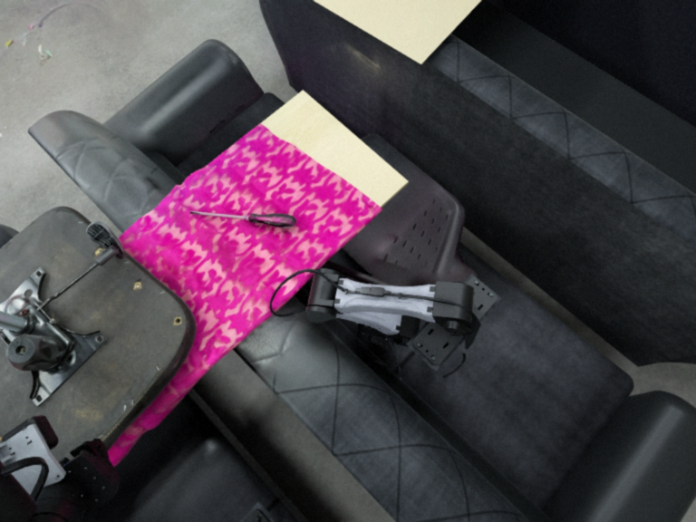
How much farther into the scene does the point at (279, 68) lie than the chair tilt mechanism located at (26, 322) (meters)?
1.2 meters.
Tell me the distance from the camera to the screwdriver located at (288, 221). Answer in meters.
1.0 meters.
Please report the distance between the lens and the point at (298, 498). Answer in meters.
1.4 meters.
need distance the screwdriver located at (288, 221) to the chair tilt mechanism located at (26, 322)
Answer in meters.
0.5 meters.
Estimate the distance from the camera to the point at (591, 482). Answer in meters.
1.0 meters.
How far is the point at (332, 43) from the point at (279, 68) (meters)?
0.7 meters.
The point at (414, 268) to the point at (213, 67), how far (meters)?
0.9 meters.
Estimate depth: the point at (461, 258). Answer in meters.
1.4 meters.
